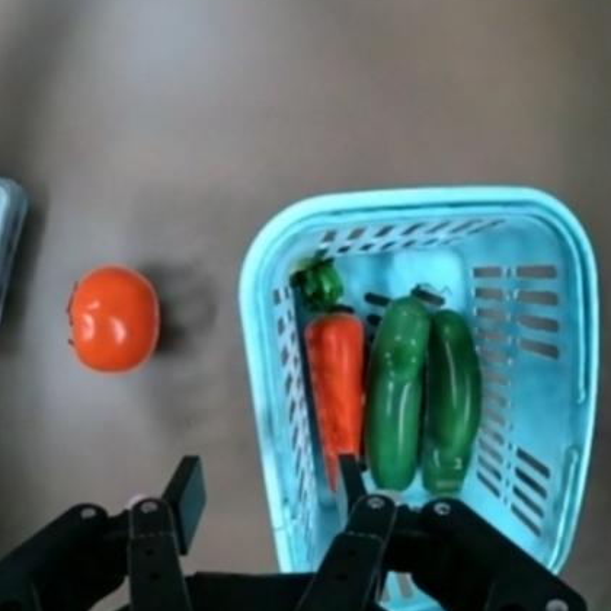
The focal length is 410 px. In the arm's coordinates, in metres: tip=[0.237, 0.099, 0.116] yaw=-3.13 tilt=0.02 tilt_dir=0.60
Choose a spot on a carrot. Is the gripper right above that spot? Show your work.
Carrot: pixel (339, 424)
Spot straight below the gripper: (274, 439)
Gap right in the image: about 0.045 m
Gap up in the image: about -0.035 m, after correcting for the viewing angle (in raw pixels, the point is above the landing spot)
Image right, in the arm's axes = (cos(yaw), sin(yaw)) = (cos(-3.13), sin(-3.13)) = (-1.000, -0.012)
Image up, in the arm's axes = (-sin(yaw), cos(yaw)) = (0.012, -1.000)
Move = gap right * image right + gap up * image up = 0.045 * (-1.000, -0.012) + (-0.035) * (0.012, -1.000) = (-0.045, 0.034) m
New position = tip + move = (0.237, 0.099) + (-0.045, 0.034) = (0.192, 0.133) m
Distance to move = sqrt((-0.045)^2 + 0.034^2) = 0.056 m
Lined up (within 0.02 m)? 0.056 >= 0.02, so no
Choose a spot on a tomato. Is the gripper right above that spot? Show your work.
Tomato: pixel (102, 309)
Spot straight below the gripper: (274, 439)
Gap right in the image: about -0.116 m
Gap up in the image: about 0.066 m
Image right, in the arm's axes = (cos(yaw), sin(yaw)) = (cos(-3.13), sin(-3.13)) = (-1.000, -0.012)
Image up, in the arm's axes = (-sin(yaw), cos(yaw)) = (0.012, -1.000)
Move = gap right * image right + gap up * image up = -0.116 * (-1.000, -0.012) + 0.066 * (0.012, -1.000) = (0.117, -0.065) m
New position = tip + move = (0.237, 0.099) + (0.117, -0.065) = (0.354, 0.034) m
Distance to move = sqrt(0.117^2 + (-0.065)^2) = 0.134 m
Lined up (within 0.02 m)? 0.134 >= 0.02, so no
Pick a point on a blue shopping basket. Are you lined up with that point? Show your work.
Blue shopping basket: pixel (556, 239)
Spot straight below the gripper: (274, 439)
Gap right in the image: about 0.162 m
Gap up in the image: about 0.102 m
Image right, in the arm's axes = (cos(yaw), sin(yaw)) = (cos(-3.13), sin(-3.13)) = (-1.000, -0.012)
Image up, in the arm's axes = (-sin(yaw), cos(yaw)) = (0.012, -1.000)
Move = gap right * image right + gap up * image up = 0.162 * (-1.000, -0.012) + 0.102 * (0.012, -1.000) = (-0.161, -0.104) m
New position = tip + move = (0.237, 0.099) + (-0.161, -0.104) = (0.076, -0.005) m
Distance to move = sqrt((-0.161)^2 + (-0.104)^2) = 0.192 m
Lined up (within 0.02 m)? 0.192 >= 0.02, so no
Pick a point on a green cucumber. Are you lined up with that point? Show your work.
Green cucumber: pixel (448, 365)
Spot straight below the gripper: (274, 439)
Gap right in the image: about 0.132 m
Gap up in the image: about 0.010 m
Image right, in the arm's axes = (cos(yaw), sin(yaw)) = (cos(-3.13), sin(-3.13)) = (-1.000, -0.012)
Image up, in the arm's axes = (-sin(yaw), cos(yaw)) = (0.012, -1.000)
Move = gap right * image right + gap up * image up = 0.132 * (-1.000, -0.012) + 0.010 * (0.012, -1.000) = (-0.132, -0.012) m
New position = tip + move = (0.237, 0.099) + (-0.132, -0.012) = (0.105, 0.087) m
Distance to move = sqrt((-0.132)^2 + (-0.012)^2) = 0.133 m
Lined up (within 0.02 m)? 0.133 >= 0.02, so no
